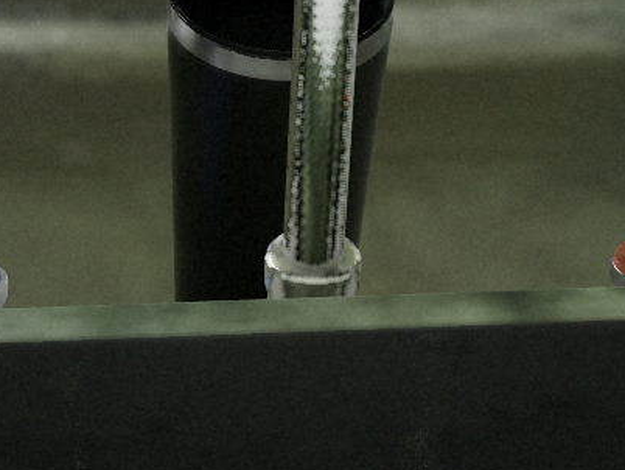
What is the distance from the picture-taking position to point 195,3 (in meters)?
1.172

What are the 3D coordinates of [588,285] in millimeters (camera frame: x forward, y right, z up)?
(1272, 115, -21)

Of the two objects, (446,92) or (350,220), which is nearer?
(350,220)

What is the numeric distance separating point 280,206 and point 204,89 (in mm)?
57

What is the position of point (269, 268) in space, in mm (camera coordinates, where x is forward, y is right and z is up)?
(911, -13, -10)

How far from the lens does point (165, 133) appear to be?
1.347 m

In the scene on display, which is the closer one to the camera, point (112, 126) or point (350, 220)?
point (350, 220)

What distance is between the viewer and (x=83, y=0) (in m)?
1.377

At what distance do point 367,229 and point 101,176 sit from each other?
0.119 metres

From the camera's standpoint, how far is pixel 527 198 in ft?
4.339

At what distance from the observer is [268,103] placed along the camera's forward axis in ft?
3.708

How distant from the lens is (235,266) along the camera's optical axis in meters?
1.187

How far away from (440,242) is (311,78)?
0.435 m

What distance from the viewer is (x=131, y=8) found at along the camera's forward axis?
4.535 ft

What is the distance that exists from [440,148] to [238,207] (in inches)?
7.98

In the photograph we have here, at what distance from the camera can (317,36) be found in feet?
2.819

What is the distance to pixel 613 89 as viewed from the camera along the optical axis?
1391 mm

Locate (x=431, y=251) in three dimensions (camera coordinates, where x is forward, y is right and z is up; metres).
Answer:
(1.292, 0.050, -0.007)

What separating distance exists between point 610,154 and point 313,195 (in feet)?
1.563

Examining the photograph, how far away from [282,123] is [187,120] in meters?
0.042
